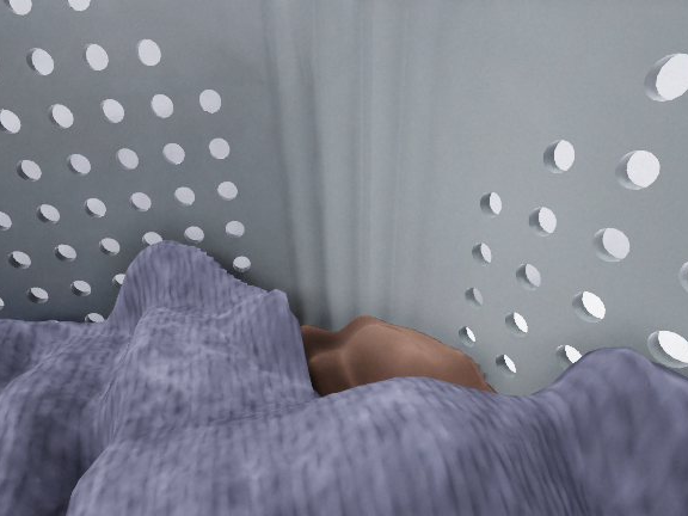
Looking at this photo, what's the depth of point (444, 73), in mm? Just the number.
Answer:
69
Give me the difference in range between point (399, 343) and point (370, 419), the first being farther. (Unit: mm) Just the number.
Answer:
44
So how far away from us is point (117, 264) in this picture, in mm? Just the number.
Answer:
87
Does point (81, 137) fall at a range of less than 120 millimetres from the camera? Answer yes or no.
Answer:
yes
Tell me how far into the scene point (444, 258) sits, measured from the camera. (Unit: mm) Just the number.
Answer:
81
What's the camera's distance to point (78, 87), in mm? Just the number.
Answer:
70
